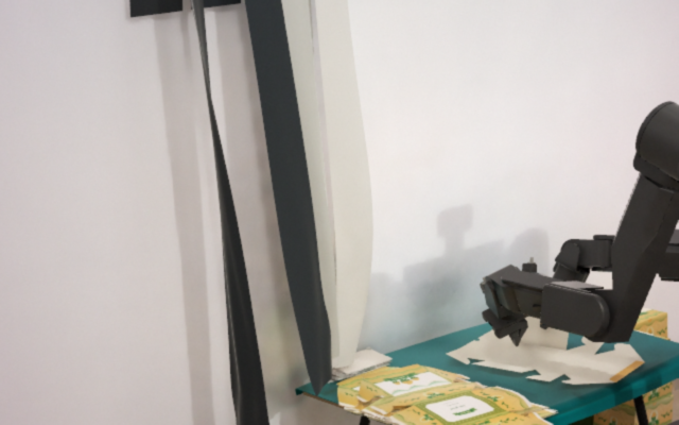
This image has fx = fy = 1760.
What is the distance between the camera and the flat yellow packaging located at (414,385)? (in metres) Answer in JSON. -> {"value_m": 3.53}
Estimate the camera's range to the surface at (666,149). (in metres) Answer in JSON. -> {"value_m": 3.17}
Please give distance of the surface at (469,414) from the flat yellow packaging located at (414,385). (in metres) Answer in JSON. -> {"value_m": 0.19}
